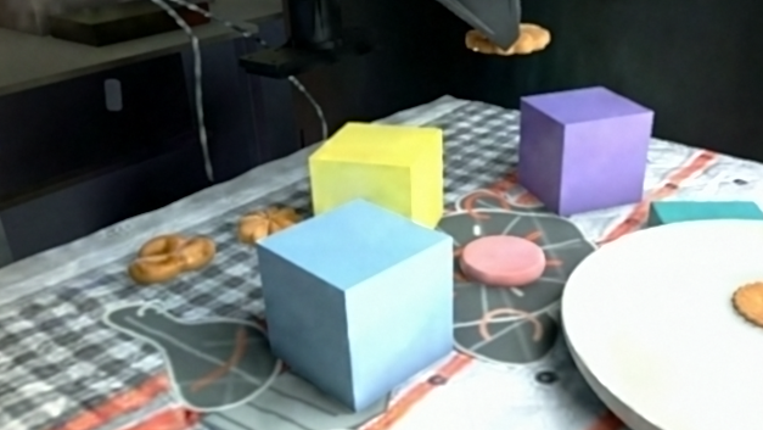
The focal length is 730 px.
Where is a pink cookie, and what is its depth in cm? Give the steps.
Pixel: (486, 263)
Endpoints: (459, 261), (544, 261)
Size in the image = 544 - 459 = 85 px
Physical size ≈ 4.5 cm
Depth = focal length × physical size / size in the image = 730 × 4.5 / 85 = 38.6 cm
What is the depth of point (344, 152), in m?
0.405
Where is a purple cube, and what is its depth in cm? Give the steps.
Pixel: (565, 134)
Endpoints: (518, 149), (647, 154)
Size in the image = √((647 - 518)² + (154 - 149)²) = 129 px
Physical size ≈ 8.2 cm
Depth = focal length × physical size / size in the image = 730 × 8.2 / 129 = 46.4 cm
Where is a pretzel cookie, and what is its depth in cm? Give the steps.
Pixel: (170, 247)
Endpoints: (127, 269), (212, 241)
Size in the image = √((212 - 127)² + (269 - 241)²) = 89 px
Physical size ≈ 4.9 cm
Depth = focal length × physical size / size in the image = 730 × 4.9 / 89 = 40.2 cm
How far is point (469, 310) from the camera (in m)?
0.363
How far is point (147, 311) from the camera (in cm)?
37.8
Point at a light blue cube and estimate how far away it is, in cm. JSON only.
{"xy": [368, 317], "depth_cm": 28.4}
